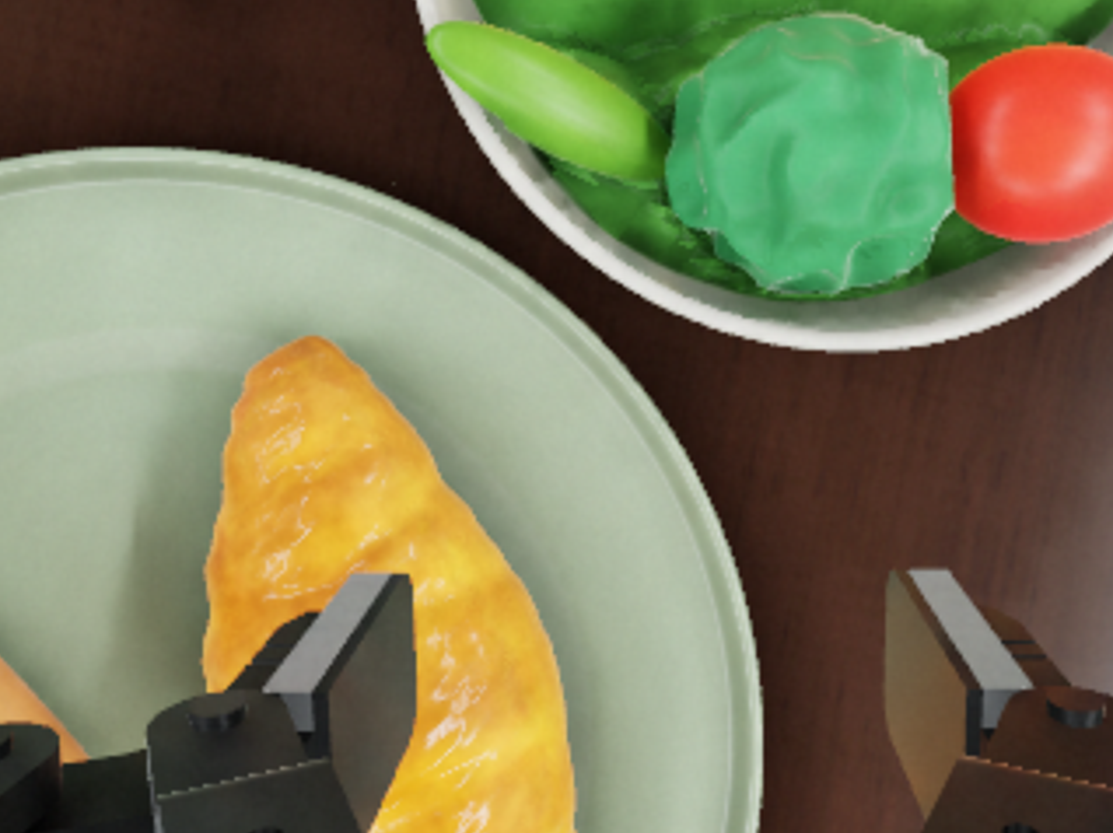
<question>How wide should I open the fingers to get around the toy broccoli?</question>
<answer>about 2.1 in</answer>
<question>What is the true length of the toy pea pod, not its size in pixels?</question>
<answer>about 2.0 in</answer>
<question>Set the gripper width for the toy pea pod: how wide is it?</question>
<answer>about 0.7 in</answer>
